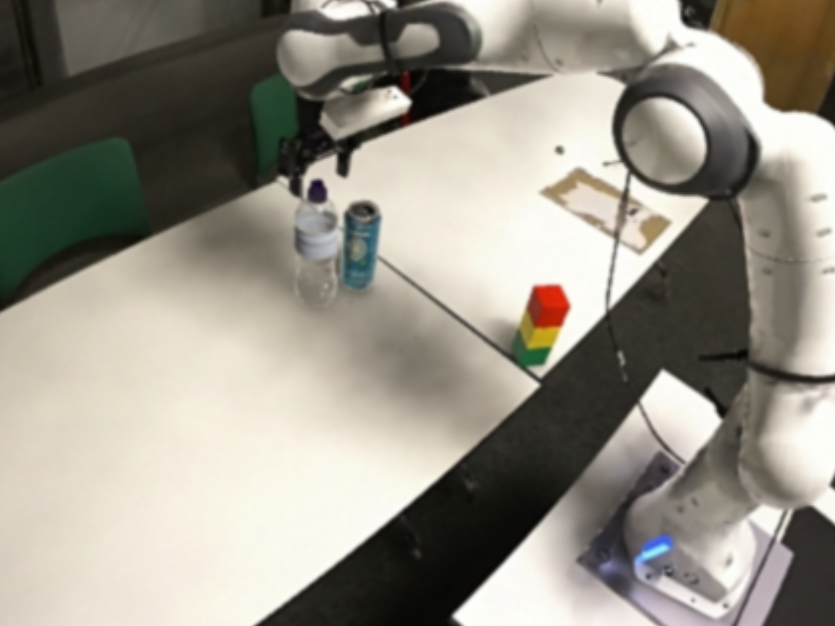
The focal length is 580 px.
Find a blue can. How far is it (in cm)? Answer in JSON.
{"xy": [360, 239], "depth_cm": 98.6}
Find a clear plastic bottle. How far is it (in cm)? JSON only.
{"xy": [322, 219], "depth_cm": 90.1}
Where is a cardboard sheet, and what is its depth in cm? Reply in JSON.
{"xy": [571, 195], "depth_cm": 138.0}
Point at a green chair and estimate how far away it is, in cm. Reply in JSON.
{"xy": [45, 213], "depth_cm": 130.7}
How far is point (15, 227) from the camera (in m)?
1.25
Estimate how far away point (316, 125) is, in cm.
77.3
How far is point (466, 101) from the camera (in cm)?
196.6
